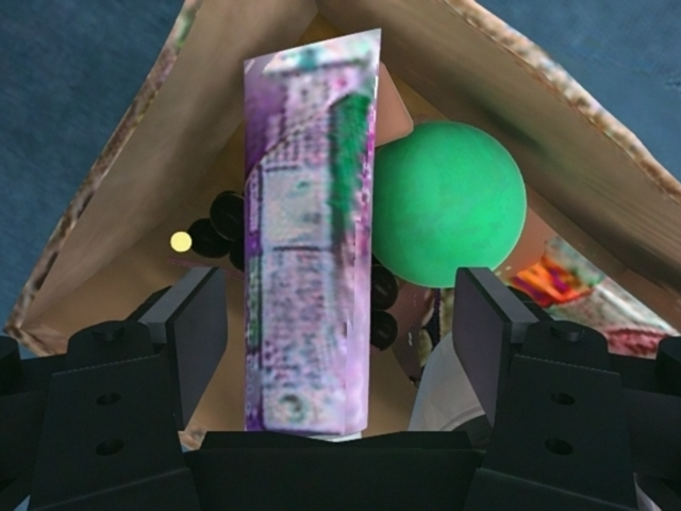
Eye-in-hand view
[request] Tell me if the point at (552, 134) is farther away than the point at (383, 159). Write 1 for yes and 0 for no.
[reply] 0
[request] Tell me the distance between the camera and the point at (660, 355).
[reply] About 78 mm
[request] What's the z-distance of the point at (291, 287) from the camera?
[reply] About 139 mm
[request] Which is the far one, the point at (148, 333) or the point at (561, 434)?
[reply] The point at (148, 333)
[request] Find the depth of the point at (661, 233).
[reply] About 173 mm
[request] Using depth, how far is the point at (552, 134) from the point at (383, 159)?
[reply] About 57 mm
